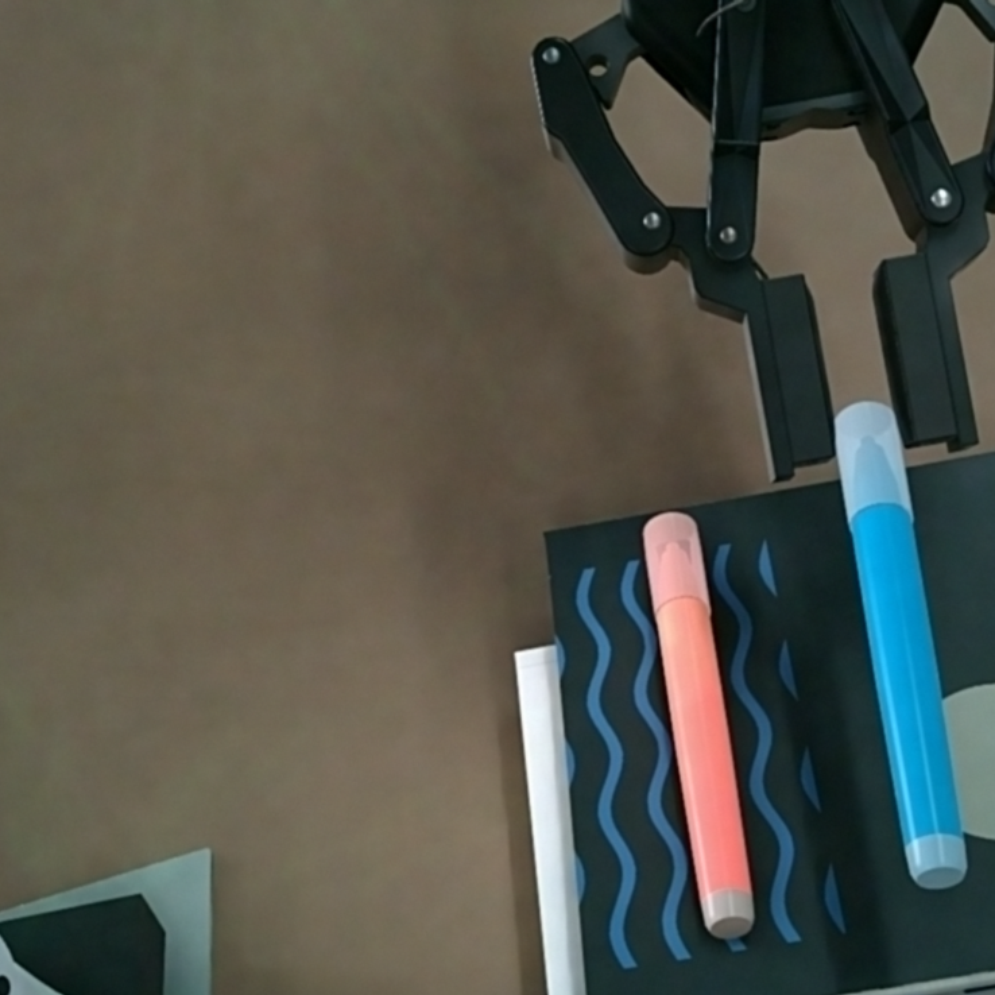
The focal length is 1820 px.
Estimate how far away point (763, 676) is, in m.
0.493
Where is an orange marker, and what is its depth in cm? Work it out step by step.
Location: (707, 724)
Edge pixels: (680, 772), (733, 764)
Apparent size = √((733 − 680)² + (772 − 764)²) = 54 px
Real size ≈ 1.4 cm
Depth = focal length × real size / apparent size = 1820 × 1.4 / 54 = 47.2 cm
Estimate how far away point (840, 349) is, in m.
0.648
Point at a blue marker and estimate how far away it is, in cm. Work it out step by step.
Location: (899, 708)
Edge pixels: (879, 701), (941, 691)
Apparent size = √((941 − 879)² + (701 − 691)²) = 63 px
Real size ≈ 1.4 cm
Depth = focal length × real size / apparent size = 1820 × 1.4 / 63 = 40.4 cm
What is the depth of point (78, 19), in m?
0.890
